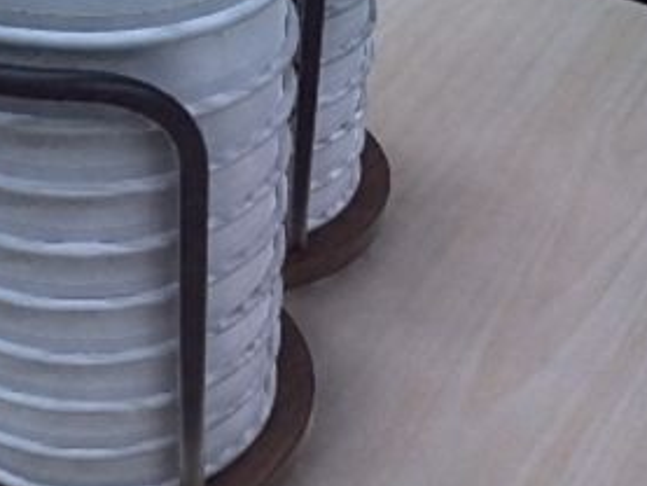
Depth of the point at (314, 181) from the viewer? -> Depth: 36.9 cm.
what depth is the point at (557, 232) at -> Somewhere near 40.7 cm.
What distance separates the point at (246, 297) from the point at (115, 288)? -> About 3.8 cm.
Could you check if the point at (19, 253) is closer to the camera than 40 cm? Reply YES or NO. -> YES
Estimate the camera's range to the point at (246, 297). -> Depth: 28.1 cm.
